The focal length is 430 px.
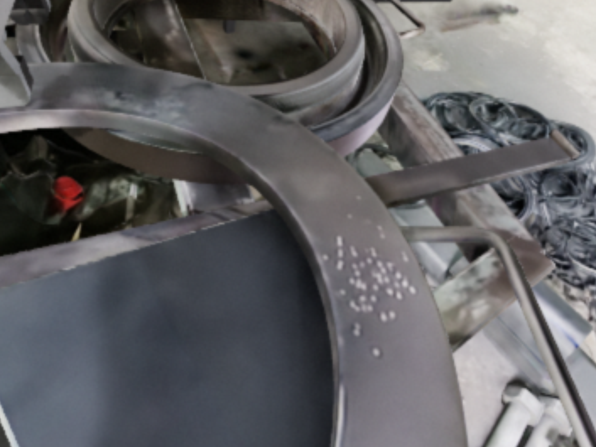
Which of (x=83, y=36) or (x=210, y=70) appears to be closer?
(x=83, y=36)

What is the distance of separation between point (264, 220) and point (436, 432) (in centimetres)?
11.5

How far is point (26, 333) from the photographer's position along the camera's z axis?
0.18 metres

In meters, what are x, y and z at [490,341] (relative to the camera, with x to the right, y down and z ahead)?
(0.491, 0.282, 1.136)

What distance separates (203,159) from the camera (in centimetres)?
28.2

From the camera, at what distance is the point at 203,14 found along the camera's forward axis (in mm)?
485

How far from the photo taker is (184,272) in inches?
7.81

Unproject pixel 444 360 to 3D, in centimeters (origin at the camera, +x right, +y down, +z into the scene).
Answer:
(5.5, 4.8, 16.8)

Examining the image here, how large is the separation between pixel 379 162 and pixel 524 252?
3.378 feet

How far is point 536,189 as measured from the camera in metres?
1.30

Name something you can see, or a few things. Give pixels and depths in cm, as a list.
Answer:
- long grey bolt (515, 397): 101.5 cm

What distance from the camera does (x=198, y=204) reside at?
0.30m

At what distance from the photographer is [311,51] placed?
1679mm

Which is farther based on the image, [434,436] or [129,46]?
[129,46]

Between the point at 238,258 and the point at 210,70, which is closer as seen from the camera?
the point at 238,258

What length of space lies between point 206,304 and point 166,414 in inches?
1.63

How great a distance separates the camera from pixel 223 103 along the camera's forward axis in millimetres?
235

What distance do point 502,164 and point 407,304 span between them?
0.749 feet
